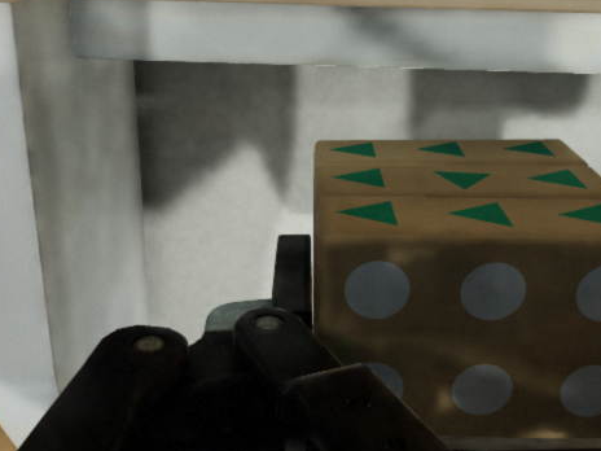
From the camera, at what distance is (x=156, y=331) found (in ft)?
0.389

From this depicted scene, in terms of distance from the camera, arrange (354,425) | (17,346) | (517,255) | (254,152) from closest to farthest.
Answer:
(354,425) < (517,255) < (17,346) < (254,152)

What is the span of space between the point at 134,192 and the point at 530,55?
0.120 meters

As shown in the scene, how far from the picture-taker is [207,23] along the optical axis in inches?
6.11

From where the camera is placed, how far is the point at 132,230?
22.0 cm

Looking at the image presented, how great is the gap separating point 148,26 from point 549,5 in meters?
0.087

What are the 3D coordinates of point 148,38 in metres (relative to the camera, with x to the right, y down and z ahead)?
(-0.032, -0.039, 0.156)

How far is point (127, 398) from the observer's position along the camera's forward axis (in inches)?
4.02

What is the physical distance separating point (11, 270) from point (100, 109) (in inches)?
2.14

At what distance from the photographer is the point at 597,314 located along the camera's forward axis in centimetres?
12.1

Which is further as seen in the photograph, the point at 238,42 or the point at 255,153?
the point at 255,153

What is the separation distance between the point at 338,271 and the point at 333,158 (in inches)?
1.63

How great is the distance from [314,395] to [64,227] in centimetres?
8.0

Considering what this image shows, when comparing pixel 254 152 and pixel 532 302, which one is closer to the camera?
pixel 532 302

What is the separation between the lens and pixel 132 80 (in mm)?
217

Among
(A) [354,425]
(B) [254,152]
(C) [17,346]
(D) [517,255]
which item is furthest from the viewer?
(B) [254,152]

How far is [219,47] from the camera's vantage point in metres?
0.157

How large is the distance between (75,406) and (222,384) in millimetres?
24

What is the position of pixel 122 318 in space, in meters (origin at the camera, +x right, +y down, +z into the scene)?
(-0.050, 0.026, 0.209)

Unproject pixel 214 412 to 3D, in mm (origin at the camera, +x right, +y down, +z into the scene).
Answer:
(-13, 29, 117)

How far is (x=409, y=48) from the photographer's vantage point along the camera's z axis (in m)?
0.157

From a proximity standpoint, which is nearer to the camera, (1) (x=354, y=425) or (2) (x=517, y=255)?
(1) (x=354, y=425)

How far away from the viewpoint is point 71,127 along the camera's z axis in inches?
6.21
